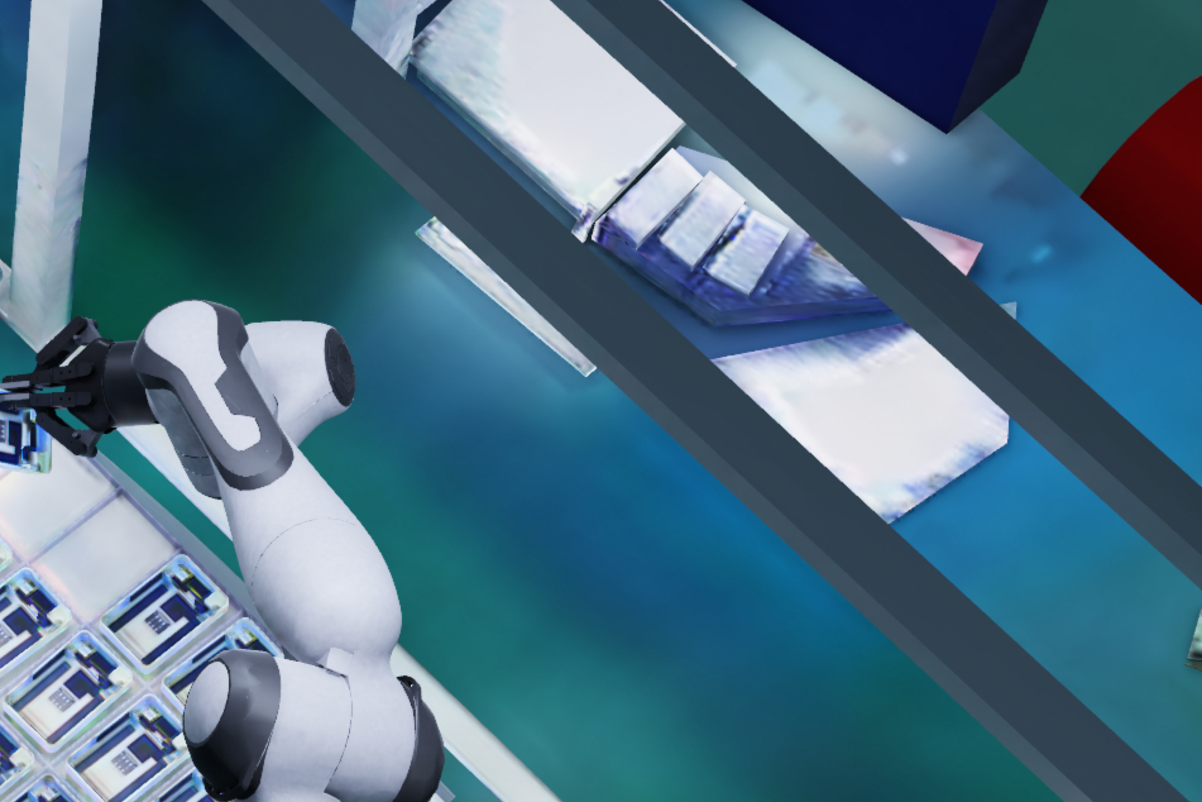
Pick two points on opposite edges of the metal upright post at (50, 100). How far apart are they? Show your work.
Real size ≈ 6.0 cm
Edges: (25, 98), (92, 104)
Apparent size = √((92 - 25)² + (104 - 98)²) = 67 px
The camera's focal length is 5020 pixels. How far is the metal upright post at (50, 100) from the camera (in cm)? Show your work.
Depth = focal length × real size / apparent size = 5020 × 6.0 / 67 = 449.6 cm
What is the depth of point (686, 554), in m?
4.784
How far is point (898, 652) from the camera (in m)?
4.759
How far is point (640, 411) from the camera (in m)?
4.850
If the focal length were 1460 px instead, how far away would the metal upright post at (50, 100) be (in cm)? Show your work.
Depth = focal length × real size / apparent size = 1460 × 6.0 / 67 = 130.7 cm
